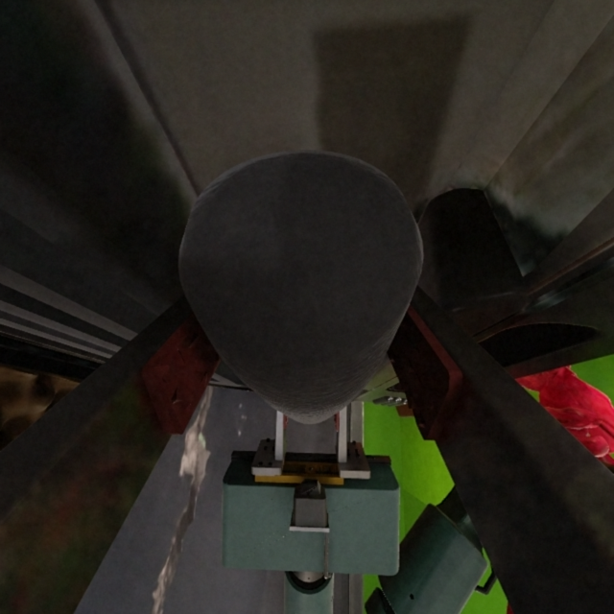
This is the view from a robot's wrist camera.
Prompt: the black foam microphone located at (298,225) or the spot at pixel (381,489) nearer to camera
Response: the black foam microphone located at (298,225)

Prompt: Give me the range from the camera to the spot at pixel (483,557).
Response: 214 millimetres

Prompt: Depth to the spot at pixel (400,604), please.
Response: 207 millimetres

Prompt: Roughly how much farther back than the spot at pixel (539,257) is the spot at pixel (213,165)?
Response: 26 millimetres

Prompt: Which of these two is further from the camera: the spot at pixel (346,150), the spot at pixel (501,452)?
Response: the spot at pixel (346,150)

